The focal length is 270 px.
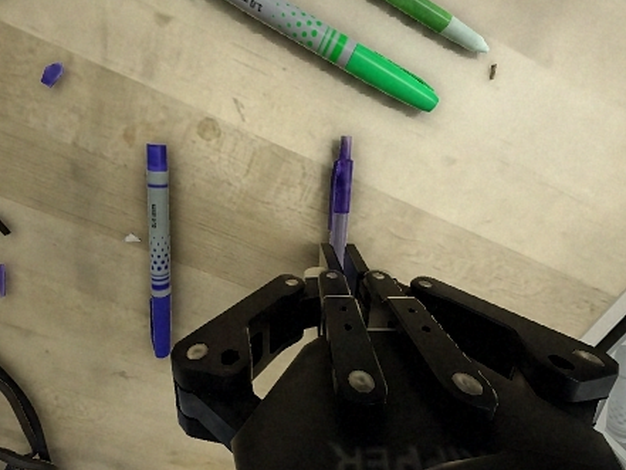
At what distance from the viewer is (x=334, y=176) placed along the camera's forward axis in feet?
0.465

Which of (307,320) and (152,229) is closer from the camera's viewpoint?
(307,320)

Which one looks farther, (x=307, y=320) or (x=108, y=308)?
(x=108, y=308)

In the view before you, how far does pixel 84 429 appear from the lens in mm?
208

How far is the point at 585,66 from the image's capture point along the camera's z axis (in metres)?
0.148

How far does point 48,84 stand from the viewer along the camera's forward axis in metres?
0.115

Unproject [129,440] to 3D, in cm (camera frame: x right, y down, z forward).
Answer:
(-15.5, 16.5, 21.7)

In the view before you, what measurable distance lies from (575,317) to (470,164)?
141 millimetres

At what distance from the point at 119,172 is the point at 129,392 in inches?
6.64

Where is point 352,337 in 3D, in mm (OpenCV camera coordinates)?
(9, 28, 81)

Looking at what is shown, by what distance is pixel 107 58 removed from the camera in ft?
0.383

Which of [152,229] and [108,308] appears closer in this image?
[152,229]

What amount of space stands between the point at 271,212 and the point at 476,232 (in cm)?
12.8

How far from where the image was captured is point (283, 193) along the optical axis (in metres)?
0.154

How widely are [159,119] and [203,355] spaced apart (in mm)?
124

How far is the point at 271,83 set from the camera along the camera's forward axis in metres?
0.131

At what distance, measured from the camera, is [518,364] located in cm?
9.4

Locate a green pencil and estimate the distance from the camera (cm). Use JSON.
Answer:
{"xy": [460, 33], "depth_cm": 12.7}
